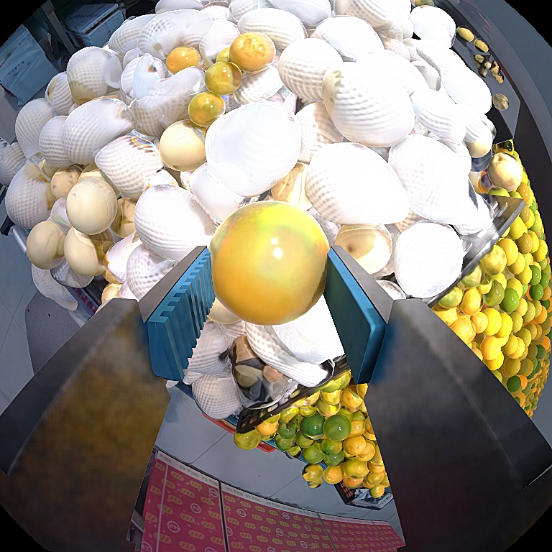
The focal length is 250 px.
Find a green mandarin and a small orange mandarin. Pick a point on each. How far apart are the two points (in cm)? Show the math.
Green mandarin: pixel (332, 425), depth ≈ 40.3 cm
Small orange mandarin: pixel (282, 256), depth ≈ 6.9 cm
Difference across the image ≈ 30.8 cm
Depth difference = 40.3 - 6.9 = 33.4 cm
Distance = √(difference across the image² + depth difference²) = √(30.8² + 33.4²) = 45.4 cm
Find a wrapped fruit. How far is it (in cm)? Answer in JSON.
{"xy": [374, 106], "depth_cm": 18.7}
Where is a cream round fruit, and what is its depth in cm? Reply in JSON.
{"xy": [511, 172], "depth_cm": 28.4}
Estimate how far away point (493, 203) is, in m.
0.29
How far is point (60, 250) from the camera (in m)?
0.29
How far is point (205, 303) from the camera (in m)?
0.07
